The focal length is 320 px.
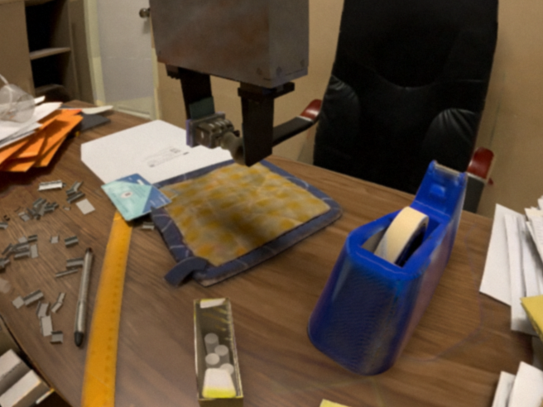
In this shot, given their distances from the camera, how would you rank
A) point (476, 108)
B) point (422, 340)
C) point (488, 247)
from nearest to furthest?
point (422, 340) → point (488, 247) → point (476, 108)

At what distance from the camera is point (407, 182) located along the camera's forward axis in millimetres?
918

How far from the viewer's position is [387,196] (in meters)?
0.442

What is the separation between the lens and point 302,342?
25.0cm

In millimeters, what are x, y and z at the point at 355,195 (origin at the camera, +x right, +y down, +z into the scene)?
(117, -10, 441)

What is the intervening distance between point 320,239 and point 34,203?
39.2 cm

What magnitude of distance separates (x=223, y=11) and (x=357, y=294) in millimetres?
210

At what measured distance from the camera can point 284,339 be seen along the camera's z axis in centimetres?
25.2

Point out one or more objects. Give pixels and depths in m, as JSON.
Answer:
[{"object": "hand stamp", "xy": [224, 137], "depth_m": 0.292}, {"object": "yellow checkered cloth mat", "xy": [229, 218], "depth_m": 0.367}, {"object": "clear plastic cup", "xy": [21, 109], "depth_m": 0.449}, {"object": "blue tape dispenser", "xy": [348, 332], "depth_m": 0.214}]

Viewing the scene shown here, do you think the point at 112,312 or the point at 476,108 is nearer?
the point at 112,312

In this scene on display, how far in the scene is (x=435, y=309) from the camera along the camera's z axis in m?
0.273

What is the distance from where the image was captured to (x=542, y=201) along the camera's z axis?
14.98 inches

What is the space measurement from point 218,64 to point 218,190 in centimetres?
21.4

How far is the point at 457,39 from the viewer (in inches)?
25.51

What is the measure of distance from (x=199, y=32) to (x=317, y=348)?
0.874 ft

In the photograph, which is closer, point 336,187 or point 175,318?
point 175,318

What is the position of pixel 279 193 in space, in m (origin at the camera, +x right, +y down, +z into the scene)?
(0.010, -0.012, 0.418)

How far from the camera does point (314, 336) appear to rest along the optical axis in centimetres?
24.3
